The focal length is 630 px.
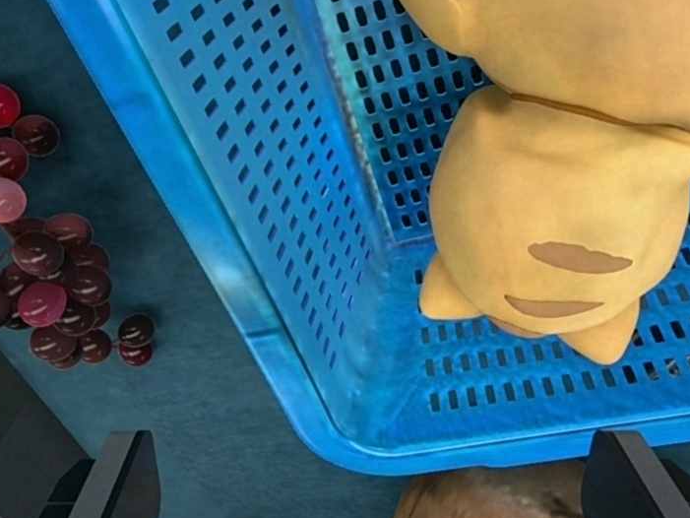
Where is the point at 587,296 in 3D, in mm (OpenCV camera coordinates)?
(75, 12, 196)

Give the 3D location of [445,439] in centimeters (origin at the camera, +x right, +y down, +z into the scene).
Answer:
(3.8, 6.8, 23.9)

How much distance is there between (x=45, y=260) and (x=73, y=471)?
0.162 meters

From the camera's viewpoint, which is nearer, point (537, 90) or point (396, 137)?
point (537, 90)

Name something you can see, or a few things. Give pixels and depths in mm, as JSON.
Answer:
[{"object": "grapes", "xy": [61, 284], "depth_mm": 267}]

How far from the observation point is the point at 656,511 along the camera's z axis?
100mm

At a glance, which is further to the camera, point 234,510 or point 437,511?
point 234,510

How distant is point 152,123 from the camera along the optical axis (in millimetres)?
167

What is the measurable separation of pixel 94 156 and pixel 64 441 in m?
0.386

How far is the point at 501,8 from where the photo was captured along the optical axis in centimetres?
17.7

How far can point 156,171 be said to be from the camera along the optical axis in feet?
0.576

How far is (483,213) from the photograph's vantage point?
0.641ft

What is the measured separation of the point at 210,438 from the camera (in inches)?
16.23

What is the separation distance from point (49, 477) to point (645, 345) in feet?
1.690

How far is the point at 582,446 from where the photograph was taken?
0.758 feet

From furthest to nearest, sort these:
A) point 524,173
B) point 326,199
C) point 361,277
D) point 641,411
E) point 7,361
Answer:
point 7,361, point 361,277, point 326,199, point 641,411, point 524,173

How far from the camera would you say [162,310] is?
1.144ft

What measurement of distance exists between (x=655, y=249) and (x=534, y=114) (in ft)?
0.181
